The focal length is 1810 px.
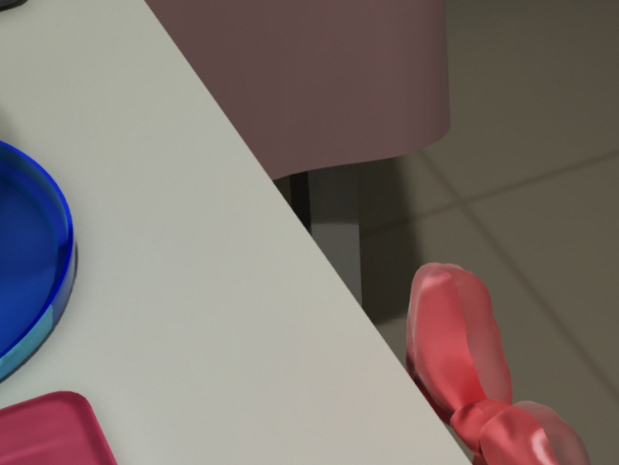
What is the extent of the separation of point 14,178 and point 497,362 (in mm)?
140

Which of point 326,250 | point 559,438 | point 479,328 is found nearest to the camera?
point 559,438

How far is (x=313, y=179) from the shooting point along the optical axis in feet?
4.048

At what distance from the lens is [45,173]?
17.59 inches

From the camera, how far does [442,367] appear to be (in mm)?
387

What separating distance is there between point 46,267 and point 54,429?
5.4 centimetres

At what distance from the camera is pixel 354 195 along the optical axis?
1.258 meters

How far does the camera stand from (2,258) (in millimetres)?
435

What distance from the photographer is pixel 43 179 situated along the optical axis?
1.468 feet

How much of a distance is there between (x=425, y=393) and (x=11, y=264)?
0.348 ft

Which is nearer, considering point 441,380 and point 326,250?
point 441,380

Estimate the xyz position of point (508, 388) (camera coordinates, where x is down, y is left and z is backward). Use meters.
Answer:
(0.034, -0.043, -0.387)

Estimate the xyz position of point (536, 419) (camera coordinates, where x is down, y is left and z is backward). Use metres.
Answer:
(0.038, -0.046, -0.363)

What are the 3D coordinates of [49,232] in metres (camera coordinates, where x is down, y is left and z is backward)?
(0.000, 0.063, -0.442)

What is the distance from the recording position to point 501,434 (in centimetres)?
37.1

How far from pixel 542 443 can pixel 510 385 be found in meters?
0.032

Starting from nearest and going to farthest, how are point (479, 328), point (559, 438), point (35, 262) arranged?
1. point (559, 438)
2. point (479, 328)
3. point (35, 262)

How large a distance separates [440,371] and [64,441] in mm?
82

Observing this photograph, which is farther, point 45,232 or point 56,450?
point 45,232

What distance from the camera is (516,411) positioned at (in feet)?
1.221

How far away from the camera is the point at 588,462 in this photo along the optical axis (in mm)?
361

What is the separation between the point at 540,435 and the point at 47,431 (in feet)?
0.351
